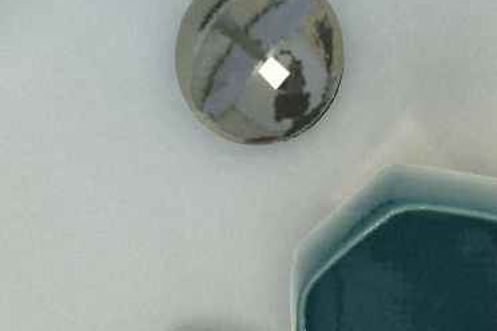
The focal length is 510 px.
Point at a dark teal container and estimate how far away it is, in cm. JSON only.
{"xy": [478, 251], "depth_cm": 19.4}
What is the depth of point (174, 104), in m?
0.216
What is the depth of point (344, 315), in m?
0.206
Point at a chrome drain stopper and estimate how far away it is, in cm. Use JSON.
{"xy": [278, 23], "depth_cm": 18.8}
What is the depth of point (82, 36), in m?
0.213
